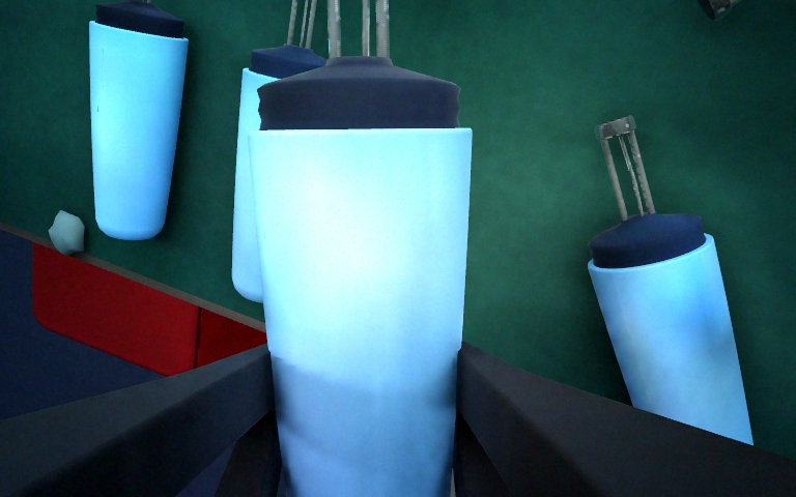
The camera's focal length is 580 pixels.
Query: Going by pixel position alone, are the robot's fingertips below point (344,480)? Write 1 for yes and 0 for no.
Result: 0.
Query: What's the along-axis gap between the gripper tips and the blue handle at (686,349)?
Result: The fingertips would draw level with the blue handle at (686,349) after a forward move of 1.8 in.
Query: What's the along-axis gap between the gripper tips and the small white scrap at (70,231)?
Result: The fingertips would draw level with the small white scrap at (70,231) after a forward move of 6.8 in.
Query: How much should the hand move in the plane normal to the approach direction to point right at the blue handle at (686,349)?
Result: To center the blue handle at (686,349) on the tool axis, the gripper moves 3.4 in to the right and 0.9 in down.
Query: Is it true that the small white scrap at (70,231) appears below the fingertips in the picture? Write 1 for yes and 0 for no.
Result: 0.
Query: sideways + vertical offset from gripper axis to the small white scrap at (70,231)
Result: In the end effector's frame, pointing the fingers straight at the small white scrap at (70,231) calls for a shift of 6.1 in to the left and 1.1 in down.
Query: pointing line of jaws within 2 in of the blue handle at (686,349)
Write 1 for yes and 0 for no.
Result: 0
